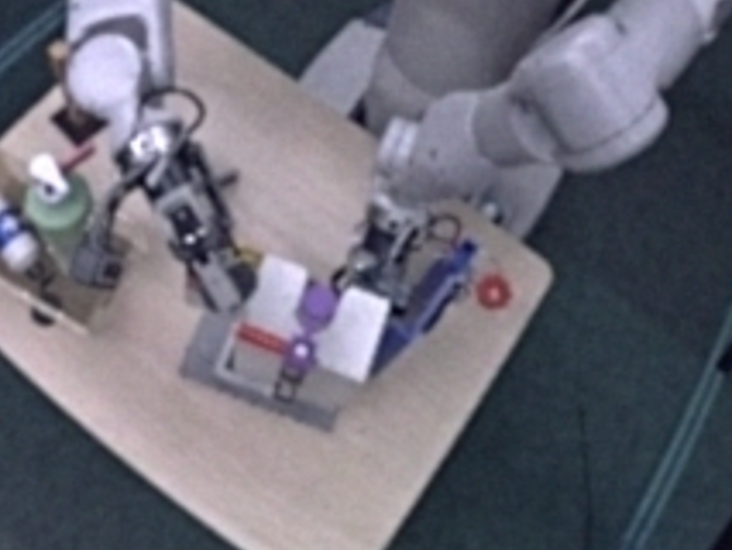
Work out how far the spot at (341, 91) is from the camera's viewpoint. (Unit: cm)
That's 140.1 cm.
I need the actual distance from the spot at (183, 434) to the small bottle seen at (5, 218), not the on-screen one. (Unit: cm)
I get 37.2 cm.
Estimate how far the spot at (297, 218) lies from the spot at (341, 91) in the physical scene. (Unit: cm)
They're about 52.5 cm apart.
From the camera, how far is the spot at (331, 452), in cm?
87.4 cm or so.
